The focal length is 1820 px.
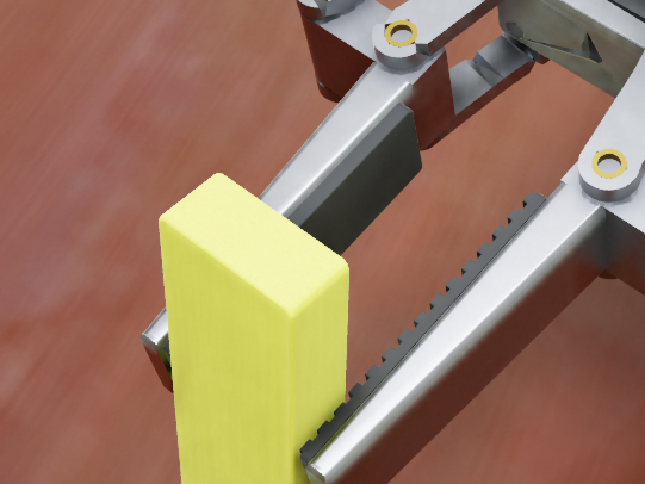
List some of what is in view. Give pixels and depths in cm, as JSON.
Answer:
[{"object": "long yellow block", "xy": [229, 279], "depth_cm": 27.4}]

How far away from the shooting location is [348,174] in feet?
1.055

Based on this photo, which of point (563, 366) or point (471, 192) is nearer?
point (563, 366)

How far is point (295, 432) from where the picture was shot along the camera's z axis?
29.1 centimetres

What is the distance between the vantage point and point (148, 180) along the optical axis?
1.586 feet

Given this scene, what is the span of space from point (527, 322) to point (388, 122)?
4.4 cm

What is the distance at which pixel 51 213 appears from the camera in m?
0.475

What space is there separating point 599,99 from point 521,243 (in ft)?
0.675

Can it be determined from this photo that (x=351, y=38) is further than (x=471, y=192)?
No

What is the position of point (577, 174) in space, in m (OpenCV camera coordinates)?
(0.044, -0.012, 0.314)

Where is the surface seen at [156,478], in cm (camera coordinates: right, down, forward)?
(-3.8, 5.5, 42.3)

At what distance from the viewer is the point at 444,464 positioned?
0.426 metres

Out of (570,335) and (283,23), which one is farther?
(283,23)

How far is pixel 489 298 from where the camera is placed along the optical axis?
30.4 centimetres

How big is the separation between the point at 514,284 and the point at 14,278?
191 mm

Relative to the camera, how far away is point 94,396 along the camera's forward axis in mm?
438

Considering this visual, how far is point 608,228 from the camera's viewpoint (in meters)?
0.315
